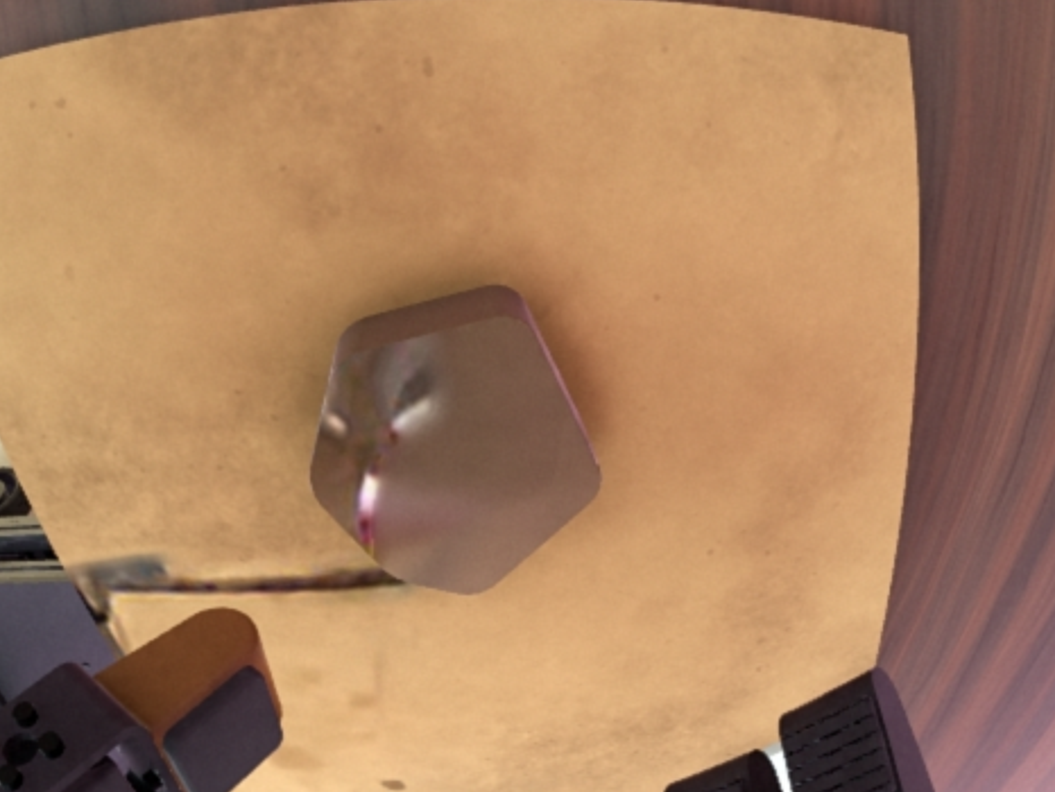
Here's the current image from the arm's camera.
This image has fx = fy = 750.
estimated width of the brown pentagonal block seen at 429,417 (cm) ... 6.1
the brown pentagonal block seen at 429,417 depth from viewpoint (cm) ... 15.7
